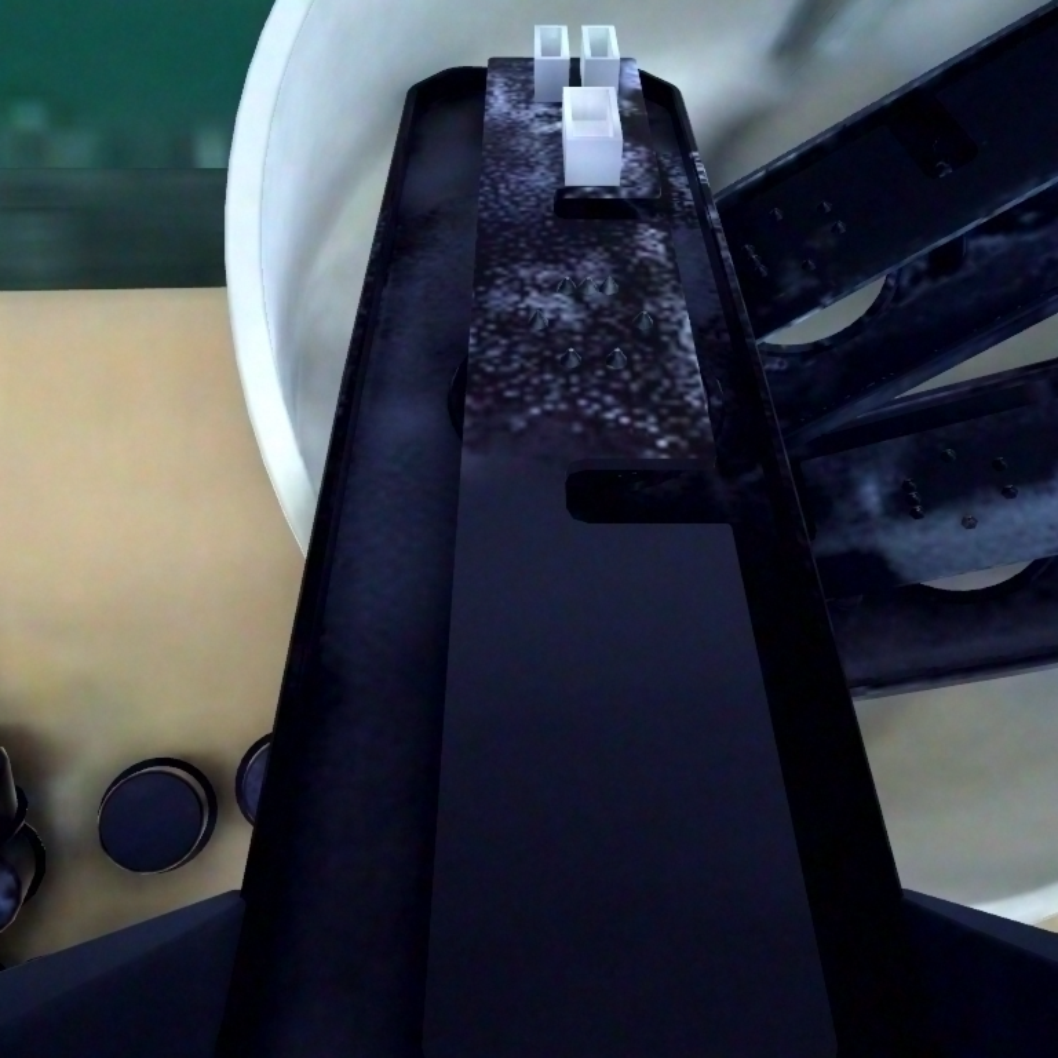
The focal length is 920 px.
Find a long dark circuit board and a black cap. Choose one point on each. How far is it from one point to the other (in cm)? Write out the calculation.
Long dark circuit board: pixel (631, 686), depth ≈ 7.3 cm
Black cap: pixel (154, 803), depth ≈ 16.1 cm
Difference across the image ≈ 8.2 cm
Depth difference = 16.1 - 7.3 = 8.8 cm
Total distance = √(difference across the image² + depth difference²) = √(8.2² + 8.8²) = 12.0 cm
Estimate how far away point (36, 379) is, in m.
0.181
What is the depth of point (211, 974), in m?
0.061
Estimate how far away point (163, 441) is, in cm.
18.5
